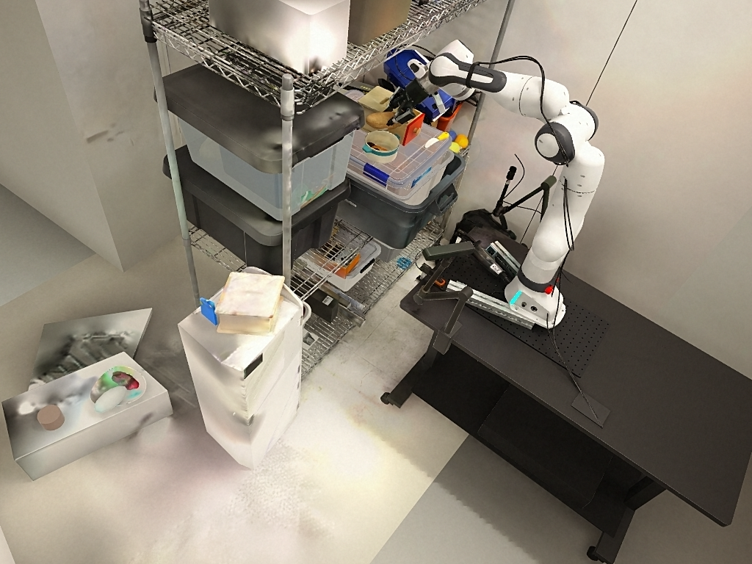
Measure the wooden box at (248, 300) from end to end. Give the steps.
True span ≈ 19.4 cm
Edge pixels: (246, 334), (251, 273)
Apparent span = sqrt((251 - 246)^2 + (334 - 273)^2) = 61 px
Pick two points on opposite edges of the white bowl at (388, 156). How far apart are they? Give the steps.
True span ≈ 12.1 cm
Edge pixels: (364, 142), (397, 151)
Apparent span = sqrt((397 - 364)^2 + (151 - 142)^2) = 34 px
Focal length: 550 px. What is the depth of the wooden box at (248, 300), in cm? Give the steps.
Depth = focal length * true span / apparent span = 550 * 19.4 / 61 = 174.9 cm
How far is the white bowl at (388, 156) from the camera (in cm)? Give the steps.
Depth = focal length * true span / apparent span = 550 * 12.1 / 34 = 195.7 cm
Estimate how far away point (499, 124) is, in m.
2.63
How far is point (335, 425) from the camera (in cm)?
241.1
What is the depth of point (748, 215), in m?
2.23
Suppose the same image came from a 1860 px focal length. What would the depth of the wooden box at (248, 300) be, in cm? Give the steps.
Depth = focal length * true span / apparent span = 1860 * 19.4 / 61 = 591.5 cm
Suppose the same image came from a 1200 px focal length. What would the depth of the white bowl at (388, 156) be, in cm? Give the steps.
Depth = focal length * true span / apparent span = 1200 * 12.1 / 34 = 427.1 cm
